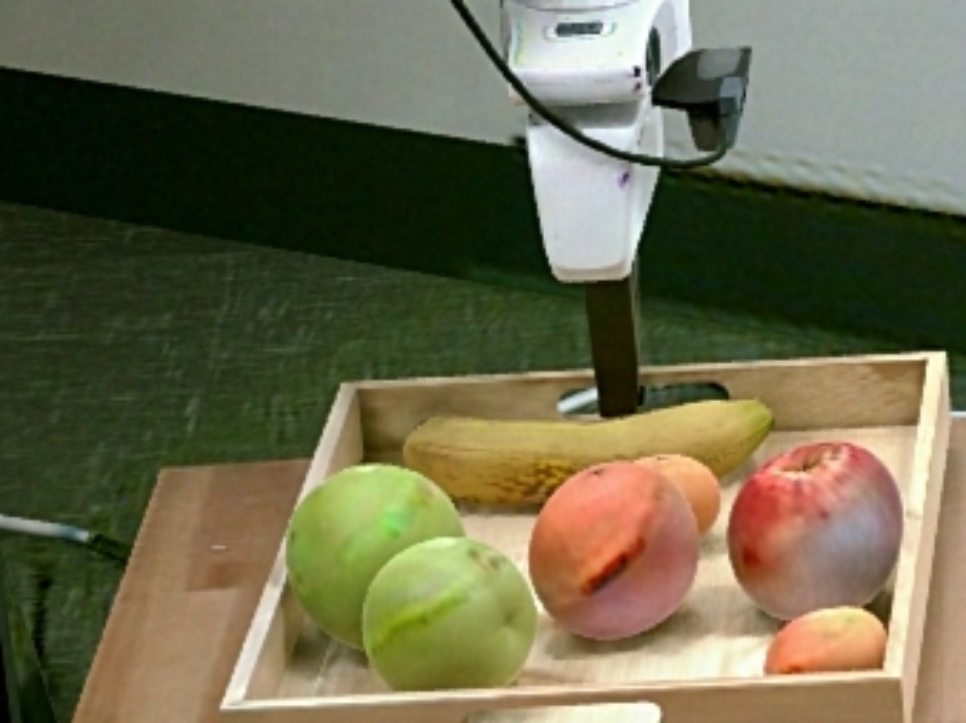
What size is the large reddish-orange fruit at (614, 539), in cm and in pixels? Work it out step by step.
Actual size ≈ 7.8 cm
Edge pixels: (614, 462), (614, 639)
Apparent size = 639 - 462 = 177 px
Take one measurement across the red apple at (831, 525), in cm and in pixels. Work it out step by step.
Actual size ≈ 7.9 cm
Edge pixels: (726, 545), (902, 513)
Apparent size = √((902 - 726)² + (545 - 513)²) = 179 px
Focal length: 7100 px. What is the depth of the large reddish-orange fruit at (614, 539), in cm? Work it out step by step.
Depth = focal length × actual size / apparent size = 7100 × 7.8 / 177 = 312.9 cm
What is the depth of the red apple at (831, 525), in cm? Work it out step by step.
Depth = focal length × actual size / apparent size = 7100 × 7.9 / 179 = 313.4 cm
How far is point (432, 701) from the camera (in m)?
2.989
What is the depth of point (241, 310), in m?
5.332
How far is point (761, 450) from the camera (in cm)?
334.7
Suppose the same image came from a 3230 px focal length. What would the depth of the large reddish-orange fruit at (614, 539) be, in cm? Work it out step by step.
Depth = focal length × actual size / apparent size = 3230 × 7.8 / 177 = 142.3 cm
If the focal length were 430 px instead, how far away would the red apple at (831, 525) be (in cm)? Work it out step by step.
Depth = focal length × actual size / apparent size = 430 × 7.9 / 179 = 19.0 cm
